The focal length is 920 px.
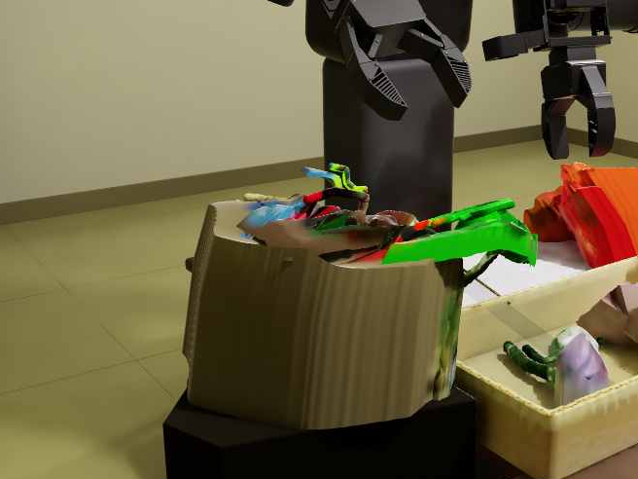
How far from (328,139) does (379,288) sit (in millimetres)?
705

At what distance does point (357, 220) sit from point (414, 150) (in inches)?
23.80

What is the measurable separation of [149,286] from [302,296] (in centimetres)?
215.2

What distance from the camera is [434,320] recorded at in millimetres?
765

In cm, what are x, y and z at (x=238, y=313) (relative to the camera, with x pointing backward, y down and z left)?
(-75.0, 6.0, 6.5)

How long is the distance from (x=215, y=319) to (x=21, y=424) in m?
1.421

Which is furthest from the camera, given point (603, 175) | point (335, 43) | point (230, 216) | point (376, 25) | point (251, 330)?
point (335, 43)

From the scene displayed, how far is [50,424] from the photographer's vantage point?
2.022m

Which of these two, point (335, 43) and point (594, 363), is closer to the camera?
point (594, 363)

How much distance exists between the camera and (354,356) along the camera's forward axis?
73.2 cm

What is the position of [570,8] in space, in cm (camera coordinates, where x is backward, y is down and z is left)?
(-120.4, -30.9, -33.6)

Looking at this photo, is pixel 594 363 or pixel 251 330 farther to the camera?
pixel 594 363

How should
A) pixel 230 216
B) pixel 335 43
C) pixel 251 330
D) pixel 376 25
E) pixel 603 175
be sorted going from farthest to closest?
pixel 335 43 > pixel 603 175 > pixel 376 25 > pixel 230 216 > pixel 251 330

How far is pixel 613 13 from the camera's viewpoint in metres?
1.324

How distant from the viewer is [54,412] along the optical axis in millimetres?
2076

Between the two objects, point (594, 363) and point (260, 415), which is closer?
point (260, 415)

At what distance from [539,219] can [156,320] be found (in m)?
1.473

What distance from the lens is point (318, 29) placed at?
1.324m

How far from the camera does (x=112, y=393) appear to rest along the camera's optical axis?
215.3 centimetres

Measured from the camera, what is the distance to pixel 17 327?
2.539 metres

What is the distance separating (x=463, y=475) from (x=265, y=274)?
25.0 centimetres

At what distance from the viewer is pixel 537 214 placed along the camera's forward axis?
4.379 ft

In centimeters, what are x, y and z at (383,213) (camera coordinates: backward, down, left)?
(-83.6, -2.4, -5.9)
